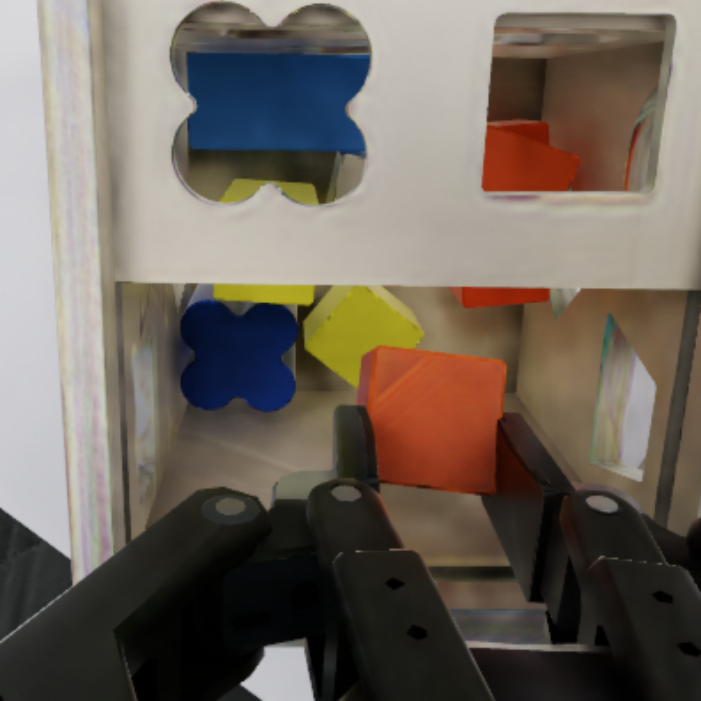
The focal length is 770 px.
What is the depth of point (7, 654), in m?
0.09
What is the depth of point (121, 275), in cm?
15.7
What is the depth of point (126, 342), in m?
0.17
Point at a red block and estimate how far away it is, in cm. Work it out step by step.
Position in the image: (425, 411)
Endpoints: (420, 488), (436, 352)
Apparent size = sqrt((436 - 420)**2 + (488 - 352)**2) = 137 px
Physical size ~ 2.8 cm
Distance = focal length * physical size / apparent size = 770 * 2.8 / 137 = 15.7 cm
